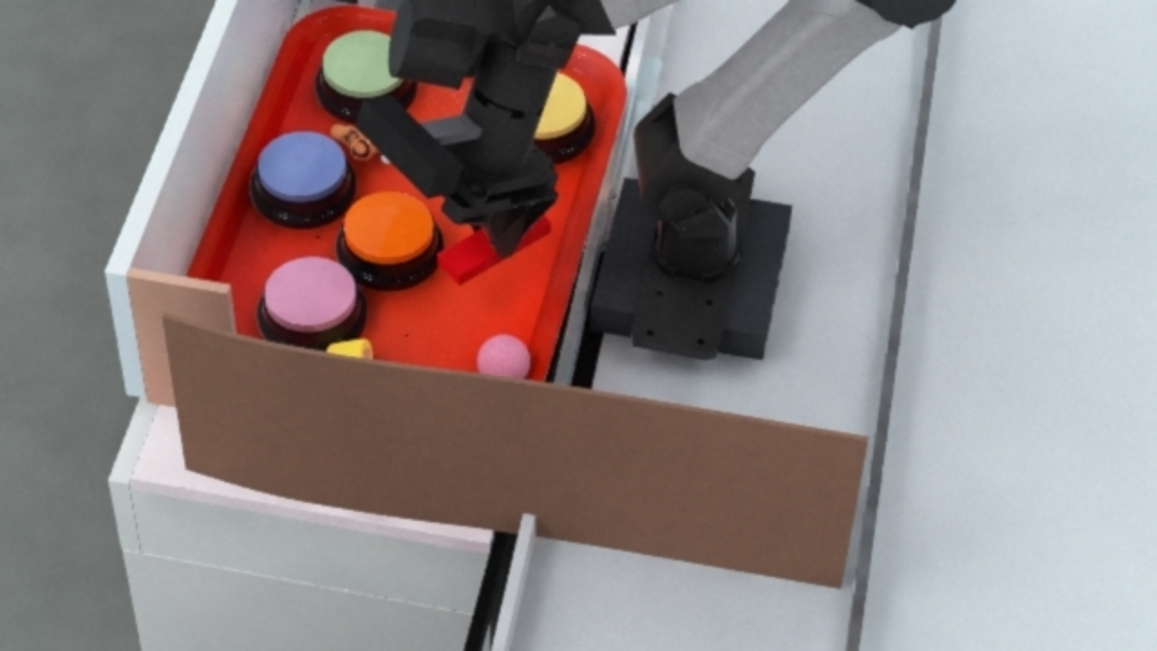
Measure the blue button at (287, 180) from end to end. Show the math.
True size ~ 8.8 cm
Opposite edges: (249, 180), (357, 180)
Size in pixels = 357 - 249 = 108 px
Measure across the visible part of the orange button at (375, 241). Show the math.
True size ~ 8.6 cm
Opposite edges: (336, 241), (444, 241)
Size in pixels = 444 - 336 = 108 px
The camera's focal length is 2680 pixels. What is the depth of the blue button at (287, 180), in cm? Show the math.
Depth = focal length * true size / size in pixels = 2680 * 8.8 / 108 = 218.4 cm
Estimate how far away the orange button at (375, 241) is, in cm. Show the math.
Depth = focal length * true size / size in pixels = 2680 * 8.6 / 108 = 213.4 cm
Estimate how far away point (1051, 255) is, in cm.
219.6
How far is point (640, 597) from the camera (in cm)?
197.7
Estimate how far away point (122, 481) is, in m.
2.051
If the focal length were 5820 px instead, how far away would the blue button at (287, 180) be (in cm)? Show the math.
Depth = focal length * true size / size in pixels = 5820 * 8.8 / 108 = 474.2 cm
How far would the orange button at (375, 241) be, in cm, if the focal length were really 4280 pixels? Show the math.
Depth = focal length * true size / size in pixels = 4280 * 8.6 / 108 = 340.8 cm
